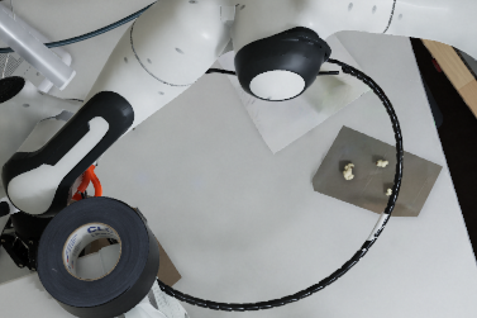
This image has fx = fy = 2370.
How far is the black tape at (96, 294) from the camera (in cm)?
310.8
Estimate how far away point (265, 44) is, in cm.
290.1
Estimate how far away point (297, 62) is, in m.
2.900
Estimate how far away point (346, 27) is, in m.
2.919
